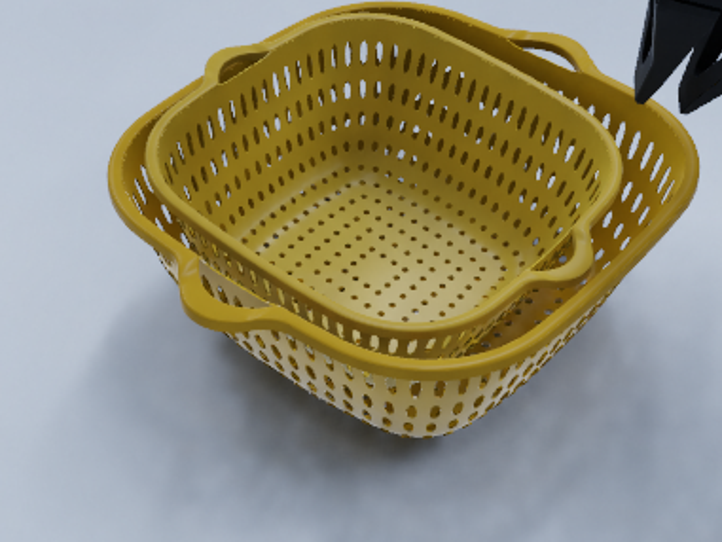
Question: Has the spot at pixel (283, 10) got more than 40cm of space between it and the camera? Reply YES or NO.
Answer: YES

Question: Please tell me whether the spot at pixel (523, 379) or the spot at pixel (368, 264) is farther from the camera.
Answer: The spot at pixel (368, 264)

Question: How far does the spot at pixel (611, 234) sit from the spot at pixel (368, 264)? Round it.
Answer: 10cm

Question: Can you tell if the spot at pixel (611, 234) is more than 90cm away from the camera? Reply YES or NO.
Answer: NO

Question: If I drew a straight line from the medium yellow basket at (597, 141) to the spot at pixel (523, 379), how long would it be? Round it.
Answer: 11cm

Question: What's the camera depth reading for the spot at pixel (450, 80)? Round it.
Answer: 58cm

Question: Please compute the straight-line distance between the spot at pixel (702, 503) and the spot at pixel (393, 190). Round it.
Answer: 20cm

